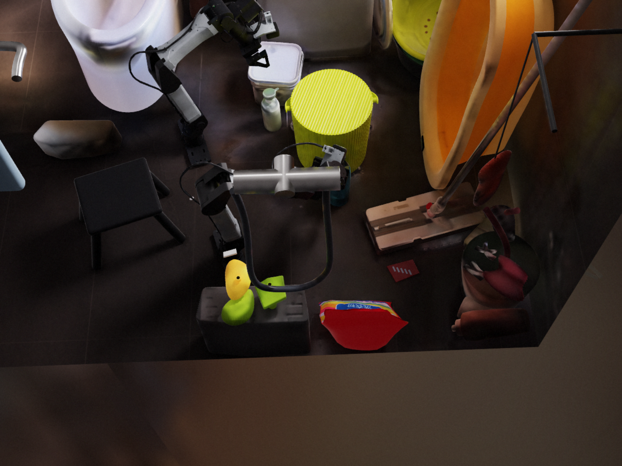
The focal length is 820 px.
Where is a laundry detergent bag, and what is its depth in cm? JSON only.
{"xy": [359, 321], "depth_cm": 222.4}
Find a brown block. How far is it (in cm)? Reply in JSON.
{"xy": [86, 143], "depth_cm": 268.8}
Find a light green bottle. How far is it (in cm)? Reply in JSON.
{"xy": [275, 123], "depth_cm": 277.3}
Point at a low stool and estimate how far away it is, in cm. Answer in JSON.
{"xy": [135, 193], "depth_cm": 244.6}
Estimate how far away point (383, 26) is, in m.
2.790
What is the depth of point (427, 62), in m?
2.682
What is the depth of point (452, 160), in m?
2.373
